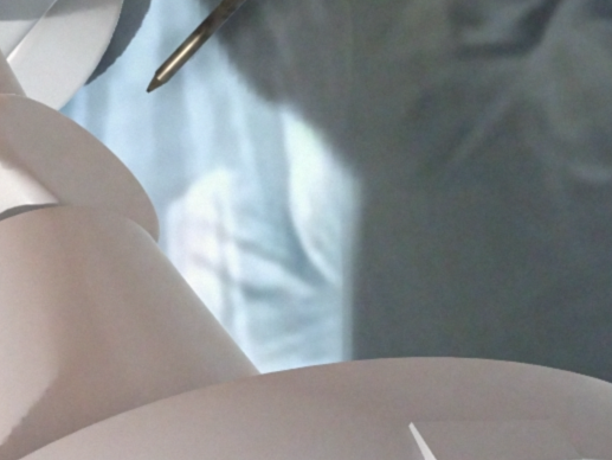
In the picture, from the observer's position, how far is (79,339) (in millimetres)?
282

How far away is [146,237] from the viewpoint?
32.6cm

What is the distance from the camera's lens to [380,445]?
0.240m

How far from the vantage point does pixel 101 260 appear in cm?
30.4

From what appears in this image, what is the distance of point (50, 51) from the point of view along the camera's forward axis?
46.9cm

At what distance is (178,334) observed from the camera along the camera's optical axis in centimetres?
29.2

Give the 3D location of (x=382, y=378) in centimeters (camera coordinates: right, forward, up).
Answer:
(1.2, 25.2, -2.4)

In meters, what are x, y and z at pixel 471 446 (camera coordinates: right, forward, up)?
(0.026, 0.248, -0.034)

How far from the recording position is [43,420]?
0.267m

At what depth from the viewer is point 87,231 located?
311 mm

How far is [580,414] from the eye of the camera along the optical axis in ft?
0.897
